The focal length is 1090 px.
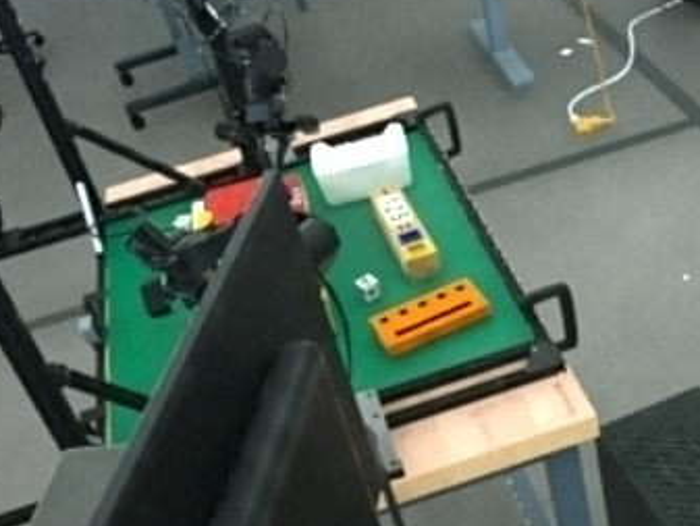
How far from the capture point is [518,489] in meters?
2.356

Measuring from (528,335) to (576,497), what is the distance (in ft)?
0.896

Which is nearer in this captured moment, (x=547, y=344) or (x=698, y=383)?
(x=547, y=344)

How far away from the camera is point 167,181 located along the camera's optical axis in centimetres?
255.0

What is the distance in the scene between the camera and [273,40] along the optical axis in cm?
201.4

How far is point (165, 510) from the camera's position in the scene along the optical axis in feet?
2.367

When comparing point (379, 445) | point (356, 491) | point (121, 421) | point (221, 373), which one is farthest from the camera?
point (121, 421)

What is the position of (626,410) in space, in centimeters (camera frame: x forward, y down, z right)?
(271.5, 37.6, 70.3)

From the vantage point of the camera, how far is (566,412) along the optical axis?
1600 mm

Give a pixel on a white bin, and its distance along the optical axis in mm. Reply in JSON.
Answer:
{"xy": [335, 175], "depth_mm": 2214}

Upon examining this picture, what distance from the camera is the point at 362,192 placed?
7.368 ft

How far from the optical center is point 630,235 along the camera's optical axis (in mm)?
3331

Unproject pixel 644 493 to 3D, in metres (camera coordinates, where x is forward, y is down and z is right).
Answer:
(1.808, 0.394, 0.503)

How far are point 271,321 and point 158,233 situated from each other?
0.779 metres

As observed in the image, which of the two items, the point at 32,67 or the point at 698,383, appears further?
the point at 698,383

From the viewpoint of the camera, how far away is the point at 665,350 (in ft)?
9.388

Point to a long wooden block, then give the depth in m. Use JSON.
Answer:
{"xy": [410, 242], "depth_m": 1.988}

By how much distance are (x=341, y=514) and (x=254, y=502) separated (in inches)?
6.81

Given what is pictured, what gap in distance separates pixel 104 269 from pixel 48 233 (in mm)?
221
